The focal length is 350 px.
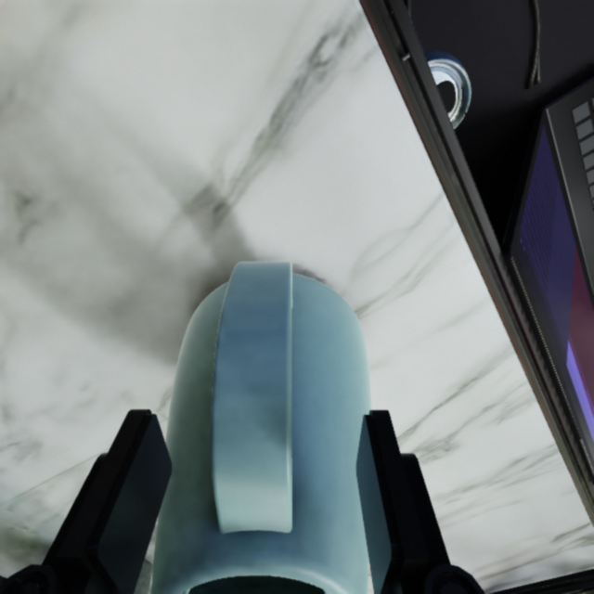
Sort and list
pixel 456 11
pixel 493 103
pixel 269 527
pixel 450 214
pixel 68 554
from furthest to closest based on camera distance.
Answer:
pixel 493 103
pixel 456 11
pixel 450 214
pixel 269 527
pixel 68 554

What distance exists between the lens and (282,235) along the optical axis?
0.24 meters

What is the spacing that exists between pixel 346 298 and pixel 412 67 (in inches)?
5.95

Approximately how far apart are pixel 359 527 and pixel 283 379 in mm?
81

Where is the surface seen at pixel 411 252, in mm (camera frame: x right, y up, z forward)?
(82, 31, 251)

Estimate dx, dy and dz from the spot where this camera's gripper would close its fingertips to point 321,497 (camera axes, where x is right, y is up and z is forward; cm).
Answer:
(2.1, -3.7, 2.3)

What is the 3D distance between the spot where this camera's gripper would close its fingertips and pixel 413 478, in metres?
0.05

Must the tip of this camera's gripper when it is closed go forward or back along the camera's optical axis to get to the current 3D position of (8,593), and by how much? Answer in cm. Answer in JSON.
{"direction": "back", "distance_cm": 4.7}

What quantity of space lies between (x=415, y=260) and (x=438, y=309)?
0.165 ft

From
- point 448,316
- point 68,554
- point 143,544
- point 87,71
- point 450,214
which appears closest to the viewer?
point 68,554

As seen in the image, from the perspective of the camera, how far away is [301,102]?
0.658 feet

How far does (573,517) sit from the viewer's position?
17.82 inches

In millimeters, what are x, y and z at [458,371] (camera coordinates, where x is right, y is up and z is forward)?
(143, -66, 314)

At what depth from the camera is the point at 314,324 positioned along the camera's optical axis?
0.21 m

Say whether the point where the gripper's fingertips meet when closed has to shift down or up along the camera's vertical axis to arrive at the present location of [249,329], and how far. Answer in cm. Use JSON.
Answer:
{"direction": "up", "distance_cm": 3.2}

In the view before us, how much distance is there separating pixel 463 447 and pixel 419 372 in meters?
0.13

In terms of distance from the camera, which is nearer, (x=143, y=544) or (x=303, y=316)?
(x=143, y=544)

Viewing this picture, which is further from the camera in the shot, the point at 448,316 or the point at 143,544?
the point at 448,316

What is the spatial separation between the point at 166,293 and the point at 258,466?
7.25 inches

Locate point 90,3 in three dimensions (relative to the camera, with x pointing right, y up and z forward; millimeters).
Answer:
(-103, 147, 177)

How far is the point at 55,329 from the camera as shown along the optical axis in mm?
285

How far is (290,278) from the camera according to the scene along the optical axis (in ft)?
0.49

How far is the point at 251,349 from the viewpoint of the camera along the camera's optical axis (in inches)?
4.82

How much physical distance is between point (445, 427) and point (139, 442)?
33.5 centimetres

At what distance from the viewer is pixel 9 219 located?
9.28 inches

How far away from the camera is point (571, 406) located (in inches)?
13.20
